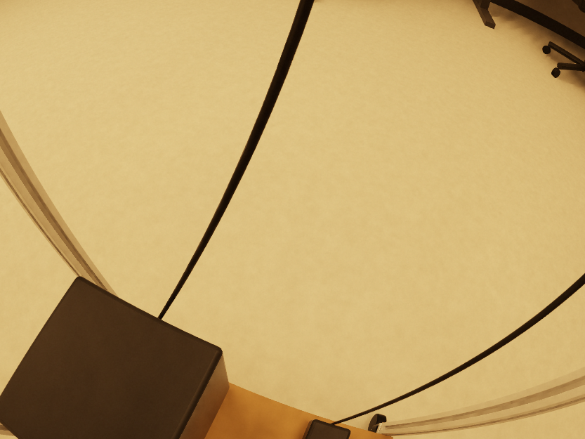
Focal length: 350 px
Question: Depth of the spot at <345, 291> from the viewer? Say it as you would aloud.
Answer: Seven hundred five millimetres

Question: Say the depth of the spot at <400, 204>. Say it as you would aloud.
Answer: Eight hundred fifty-one millimetres

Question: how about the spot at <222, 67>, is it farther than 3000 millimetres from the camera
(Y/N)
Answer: N

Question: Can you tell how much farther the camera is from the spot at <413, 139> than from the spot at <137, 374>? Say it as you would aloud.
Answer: Seven hundred forty-eight millimetres

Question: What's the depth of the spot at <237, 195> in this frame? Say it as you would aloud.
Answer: Eight hundred eight millimetres

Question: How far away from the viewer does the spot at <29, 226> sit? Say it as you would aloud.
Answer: Six hundred seventy-six millimetres

